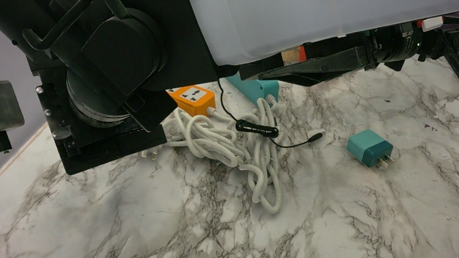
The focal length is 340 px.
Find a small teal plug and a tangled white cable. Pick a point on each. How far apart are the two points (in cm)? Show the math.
Small teal plug: pixel (367, 153), depth ≈ 45.5 cm
Tangled white cable: pixel (253, 145), depth ≈ 47.1 cm
Offset in the image plane ≈ 15.1 cm
Depth offset = 47.1 − 45.5 = 1.6 cm
Distance = √(offset in the image plane² + depth offset²) = √(15.1² + 1.6²) = 15.2 cm
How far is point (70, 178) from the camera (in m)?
0.476
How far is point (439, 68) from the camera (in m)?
0.668
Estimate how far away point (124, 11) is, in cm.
15.7
